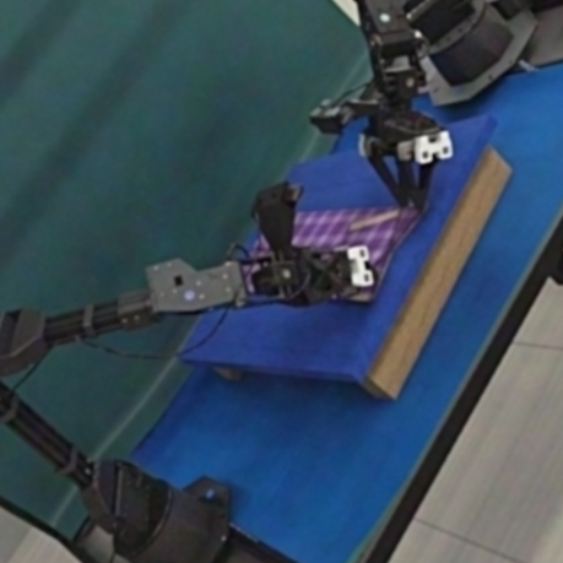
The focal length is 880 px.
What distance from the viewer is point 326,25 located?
184.3 cm

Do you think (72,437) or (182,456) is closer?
(182,456)

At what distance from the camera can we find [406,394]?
1167 millimetres

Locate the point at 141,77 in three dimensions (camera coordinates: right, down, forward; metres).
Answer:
(-0.261, -0.379, 1.639)

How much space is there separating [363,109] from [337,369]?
33.2cm

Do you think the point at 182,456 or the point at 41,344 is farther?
the point at 182,456

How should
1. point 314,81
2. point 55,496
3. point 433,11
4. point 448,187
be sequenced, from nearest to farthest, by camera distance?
point 448,187 → point 433,11 → point 55,496 → point 314,81

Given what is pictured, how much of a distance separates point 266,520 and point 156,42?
924 mm

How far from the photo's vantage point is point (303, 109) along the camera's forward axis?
5.959 feet

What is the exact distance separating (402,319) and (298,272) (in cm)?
18.6

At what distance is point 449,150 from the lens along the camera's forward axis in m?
1.133

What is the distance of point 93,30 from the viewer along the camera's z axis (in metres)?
1.589

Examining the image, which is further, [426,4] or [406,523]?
[426,4]

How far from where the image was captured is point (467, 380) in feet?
3.615

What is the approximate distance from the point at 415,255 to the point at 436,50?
464 millimetres

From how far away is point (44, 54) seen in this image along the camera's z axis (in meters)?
1.544

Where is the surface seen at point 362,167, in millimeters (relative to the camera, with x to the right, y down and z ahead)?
(130, -184, 1445)

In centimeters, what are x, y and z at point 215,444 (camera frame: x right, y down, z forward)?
(-10.9, 26.8, 143.3)

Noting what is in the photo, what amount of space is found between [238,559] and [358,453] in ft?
0.755

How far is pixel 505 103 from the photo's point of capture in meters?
1.433

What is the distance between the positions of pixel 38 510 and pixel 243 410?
44.5 centimetres

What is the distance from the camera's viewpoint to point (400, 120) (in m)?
1.149

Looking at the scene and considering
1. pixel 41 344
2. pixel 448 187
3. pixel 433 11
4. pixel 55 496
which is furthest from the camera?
pixel 55 496
